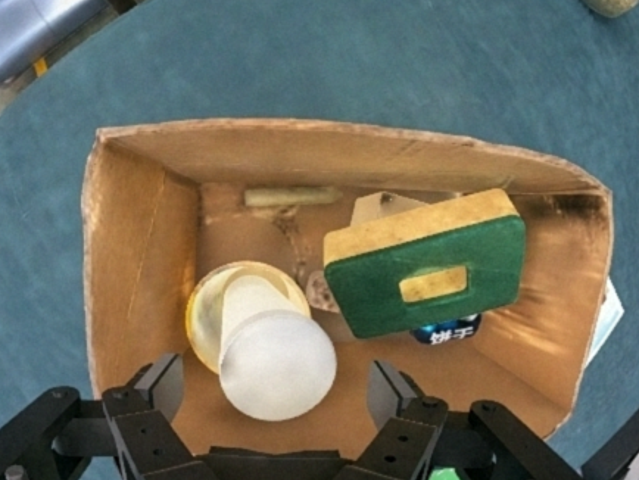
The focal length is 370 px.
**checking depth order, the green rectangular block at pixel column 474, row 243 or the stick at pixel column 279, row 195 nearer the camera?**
The green rectangular block

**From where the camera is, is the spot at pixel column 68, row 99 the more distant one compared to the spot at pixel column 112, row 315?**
Yes

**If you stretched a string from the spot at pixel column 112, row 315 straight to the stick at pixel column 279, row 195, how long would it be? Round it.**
0.15 m

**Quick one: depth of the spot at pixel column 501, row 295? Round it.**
0.20 m

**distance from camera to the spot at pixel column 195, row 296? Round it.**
0.20 m

